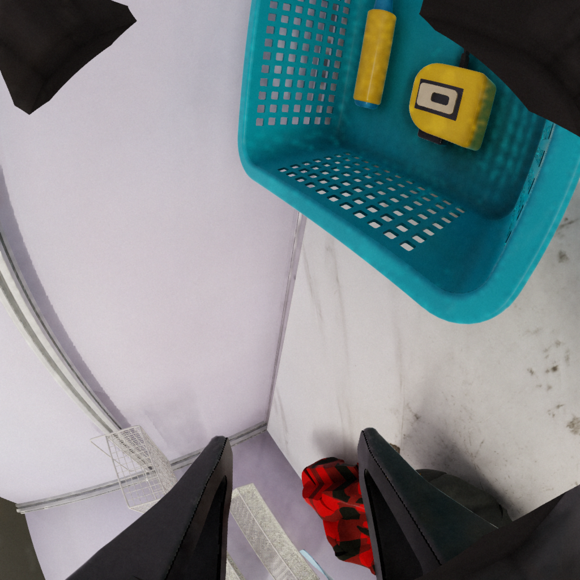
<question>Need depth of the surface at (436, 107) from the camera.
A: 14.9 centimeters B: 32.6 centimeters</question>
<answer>A</answer>
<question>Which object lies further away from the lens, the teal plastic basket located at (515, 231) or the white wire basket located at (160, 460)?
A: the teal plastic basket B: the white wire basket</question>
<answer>B</answer>
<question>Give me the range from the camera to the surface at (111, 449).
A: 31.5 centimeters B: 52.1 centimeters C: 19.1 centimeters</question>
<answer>B</answer>
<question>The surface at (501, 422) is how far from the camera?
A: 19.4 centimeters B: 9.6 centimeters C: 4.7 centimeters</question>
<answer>A</answer>
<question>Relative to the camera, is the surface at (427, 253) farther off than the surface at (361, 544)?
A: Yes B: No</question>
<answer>B</answer>
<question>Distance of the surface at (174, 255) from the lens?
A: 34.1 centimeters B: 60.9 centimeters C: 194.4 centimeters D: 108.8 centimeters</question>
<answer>A</answer>
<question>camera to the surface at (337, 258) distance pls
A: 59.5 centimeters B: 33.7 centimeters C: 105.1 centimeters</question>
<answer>B</answer>
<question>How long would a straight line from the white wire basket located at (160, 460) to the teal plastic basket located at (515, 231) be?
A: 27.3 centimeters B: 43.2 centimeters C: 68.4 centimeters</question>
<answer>C</answer>
